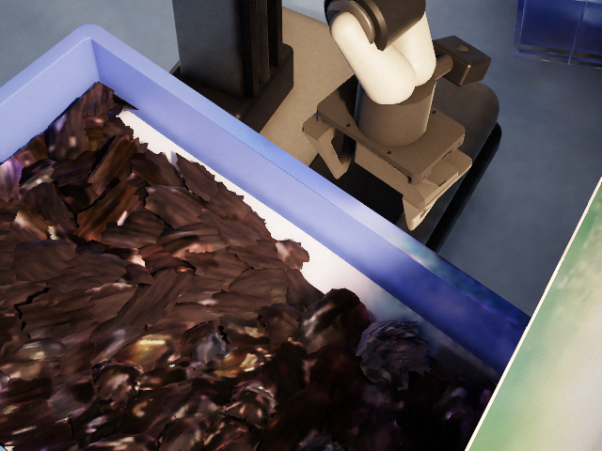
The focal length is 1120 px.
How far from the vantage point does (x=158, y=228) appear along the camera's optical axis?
1.15m

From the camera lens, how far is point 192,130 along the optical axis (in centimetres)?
118.1

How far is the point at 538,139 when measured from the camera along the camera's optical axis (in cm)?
186.2

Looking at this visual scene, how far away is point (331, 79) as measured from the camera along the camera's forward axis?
65.51 inches

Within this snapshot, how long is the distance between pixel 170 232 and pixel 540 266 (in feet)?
2.51

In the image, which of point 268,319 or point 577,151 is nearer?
point 268,319

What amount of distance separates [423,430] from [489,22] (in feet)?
3.85

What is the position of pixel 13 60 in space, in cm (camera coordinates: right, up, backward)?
(-50.7, 29.1, -197.0)

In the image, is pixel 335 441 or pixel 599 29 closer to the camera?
pixel 335 441

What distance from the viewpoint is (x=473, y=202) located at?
1787mm

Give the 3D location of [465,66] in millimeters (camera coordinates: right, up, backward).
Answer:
(130, 126, -880)

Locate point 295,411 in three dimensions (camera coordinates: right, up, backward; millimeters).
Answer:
(-5, -170, -1023)

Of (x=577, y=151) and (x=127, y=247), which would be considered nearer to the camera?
(x=127, y=247)

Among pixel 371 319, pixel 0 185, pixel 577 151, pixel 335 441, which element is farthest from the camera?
pixel 577 151

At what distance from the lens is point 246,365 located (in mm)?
1065

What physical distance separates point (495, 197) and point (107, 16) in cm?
78.3

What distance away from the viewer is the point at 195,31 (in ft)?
4.79

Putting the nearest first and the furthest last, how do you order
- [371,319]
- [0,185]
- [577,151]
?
[371,319], [0,185], [577,151]

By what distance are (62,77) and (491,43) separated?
3.276 ft

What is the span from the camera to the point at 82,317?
3.578 ft

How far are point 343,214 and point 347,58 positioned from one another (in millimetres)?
309

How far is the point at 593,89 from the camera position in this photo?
75.84 inches

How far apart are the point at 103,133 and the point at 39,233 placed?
0.470ft
